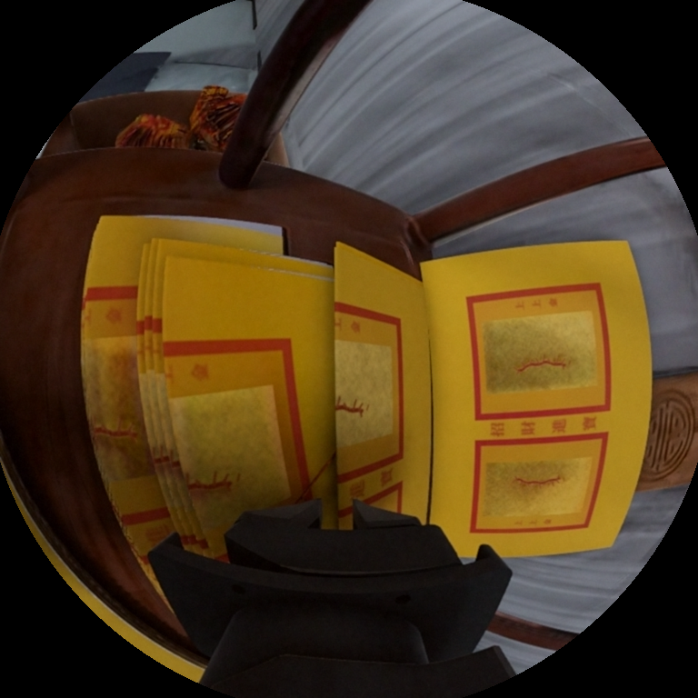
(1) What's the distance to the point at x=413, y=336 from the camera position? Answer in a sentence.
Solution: Looking through the camera, the point at x=413, y=336 is about 22.0 centimetres away.
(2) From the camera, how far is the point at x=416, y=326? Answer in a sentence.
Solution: In this image, the depth of the point at x=416, y=326 is roughly 22.5 centimetres.
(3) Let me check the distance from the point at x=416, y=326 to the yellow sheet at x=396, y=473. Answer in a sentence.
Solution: The distance from the point at x=416, y=326 to the yellow sheet at x=396, y=473 is 12.9 centimetres.
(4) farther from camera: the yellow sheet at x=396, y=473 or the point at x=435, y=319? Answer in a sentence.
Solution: Comparing the yellow sheet at x=396, y=473 with the point at x=435, y=319, the object at greater depth is the point at x=435, y=319.
